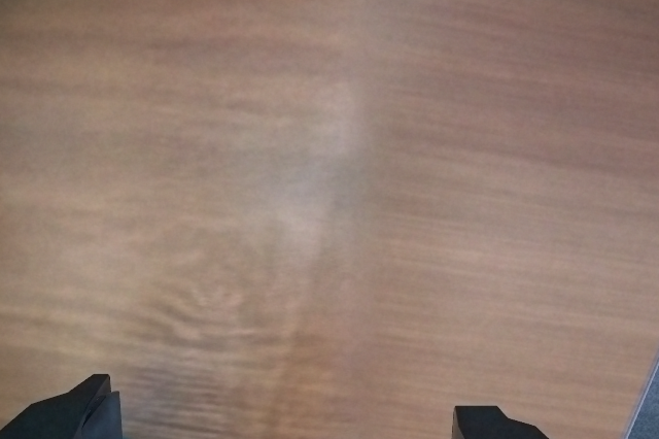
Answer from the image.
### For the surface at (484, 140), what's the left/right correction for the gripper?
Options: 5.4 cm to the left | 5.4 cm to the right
5.4 cm to the right

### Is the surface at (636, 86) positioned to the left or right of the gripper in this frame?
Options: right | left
right

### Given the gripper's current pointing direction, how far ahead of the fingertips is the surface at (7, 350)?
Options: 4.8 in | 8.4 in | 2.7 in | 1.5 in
2.7 in

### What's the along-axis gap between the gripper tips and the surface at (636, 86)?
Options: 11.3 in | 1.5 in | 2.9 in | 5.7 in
2.9 in

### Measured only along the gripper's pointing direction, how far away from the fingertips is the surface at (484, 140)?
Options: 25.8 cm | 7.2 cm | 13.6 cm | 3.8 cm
7.2 cm

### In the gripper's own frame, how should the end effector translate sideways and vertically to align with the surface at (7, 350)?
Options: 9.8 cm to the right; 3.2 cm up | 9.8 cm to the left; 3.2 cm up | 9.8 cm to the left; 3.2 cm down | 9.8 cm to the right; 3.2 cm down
9.8 cm to the left; 3.2 cm down

